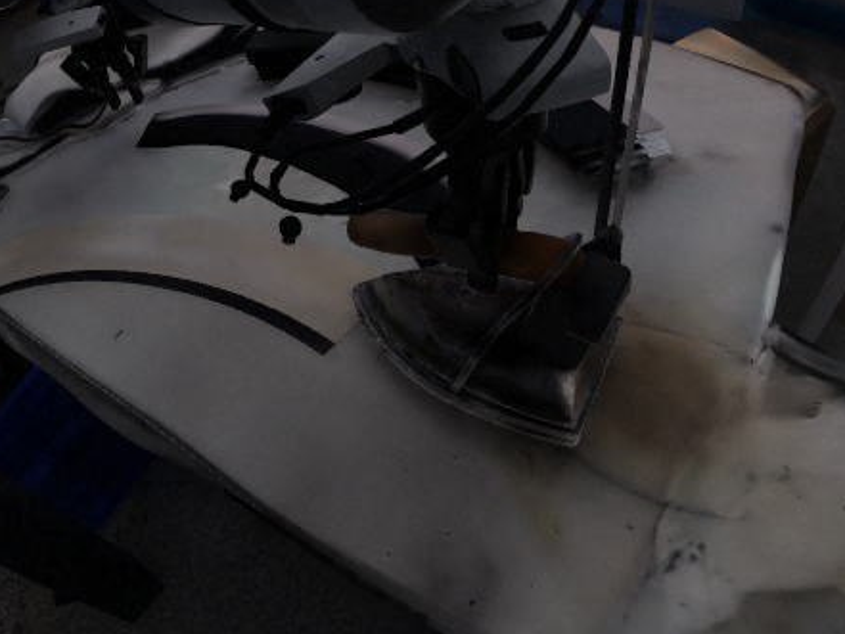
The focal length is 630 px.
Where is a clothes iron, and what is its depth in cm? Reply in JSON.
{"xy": [501, 345], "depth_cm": 45.6}
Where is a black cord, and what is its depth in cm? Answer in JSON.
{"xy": [617, 106], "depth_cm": 47.0}
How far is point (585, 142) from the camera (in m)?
0.567
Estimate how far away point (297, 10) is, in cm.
20.2
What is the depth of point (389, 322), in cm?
52.4
